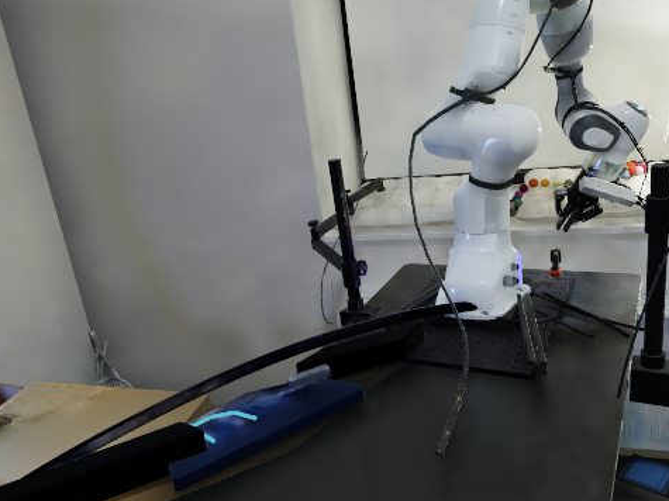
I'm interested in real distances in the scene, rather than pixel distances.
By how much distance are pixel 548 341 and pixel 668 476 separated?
95.7cm

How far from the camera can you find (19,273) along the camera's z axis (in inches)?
82.73

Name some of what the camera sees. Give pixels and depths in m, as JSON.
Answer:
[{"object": "book", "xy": [652, 487], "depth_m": 1.759}]

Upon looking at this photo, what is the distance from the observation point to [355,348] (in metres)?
1.13

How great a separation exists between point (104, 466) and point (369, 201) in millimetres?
1336

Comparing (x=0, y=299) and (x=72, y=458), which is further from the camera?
(x=0, y=299)

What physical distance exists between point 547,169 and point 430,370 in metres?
1.23

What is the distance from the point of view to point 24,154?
214.0 cm

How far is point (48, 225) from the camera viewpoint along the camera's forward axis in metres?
2.24

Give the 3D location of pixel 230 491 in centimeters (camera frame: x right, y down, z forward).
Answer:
(-14.8, 34.4, 88.1)

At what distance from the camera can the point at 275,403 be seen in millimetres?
1028

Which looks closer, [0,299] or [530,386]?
[530,386]

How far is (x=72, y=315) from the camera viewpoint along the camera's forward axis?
2.34 metres

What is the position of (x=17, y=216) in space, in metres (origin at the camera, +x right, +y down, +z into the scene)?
(-1.085, -0.118, 2.102)

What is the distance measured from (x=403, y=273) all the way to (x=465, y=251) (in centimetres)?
32.8

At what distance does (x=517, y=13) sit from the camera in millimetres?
1184

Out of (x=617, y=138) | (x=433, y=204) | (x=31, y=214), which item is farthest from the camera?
(x=31, y=214)

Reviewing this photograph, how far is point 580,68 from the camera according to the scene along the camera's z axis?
4.942 ft
